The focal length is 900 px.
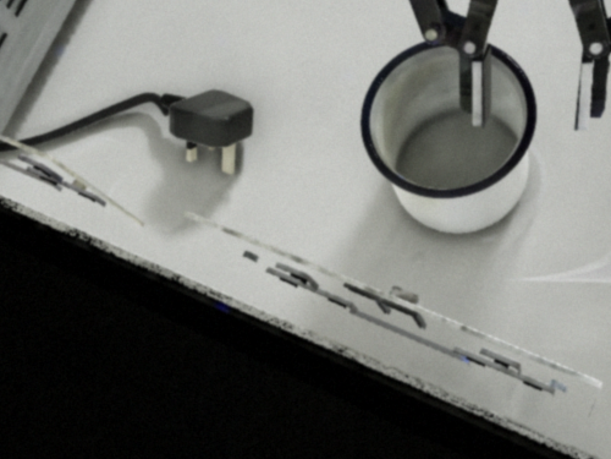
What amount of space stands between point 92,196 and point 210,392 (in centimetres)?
114.3

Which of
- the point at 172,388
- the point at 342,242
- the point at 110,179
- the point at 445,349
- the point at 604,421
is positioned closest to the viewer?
the point at 445,349

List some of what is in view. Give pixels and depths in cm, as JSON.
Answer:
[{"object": "black plug", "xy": [223, 119], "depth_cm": 55.3}]

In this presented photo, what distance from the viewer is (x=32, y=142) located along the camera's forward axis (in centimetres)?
63.2

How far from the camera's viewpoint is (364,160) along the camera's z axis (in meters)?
0.573

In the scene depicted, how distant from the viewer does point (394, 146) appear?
0.548m

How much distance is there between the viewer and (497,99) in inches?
20.71

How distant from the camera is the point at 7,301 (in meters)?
1.640

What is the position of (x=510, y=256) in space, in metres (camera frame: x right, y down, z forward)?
(0.121, 0.016, 0.532)

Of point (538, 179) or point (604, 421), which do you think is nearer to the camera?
point (604, 421)

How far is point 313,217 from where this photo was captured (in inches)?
22.46

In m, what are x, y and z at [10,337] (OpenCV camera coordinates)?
(-0.529, 0.193, 1.617)

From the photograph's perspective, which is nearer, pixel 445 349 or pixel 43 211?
pixel 445 349

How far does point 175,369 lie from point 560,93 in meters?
1.086

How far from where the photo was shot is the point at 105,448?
4.955 ft

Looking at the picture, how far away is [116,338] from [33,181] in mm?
971

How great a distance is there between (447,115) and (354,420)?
934mm

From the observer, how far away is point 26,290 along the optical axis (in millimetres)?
1637
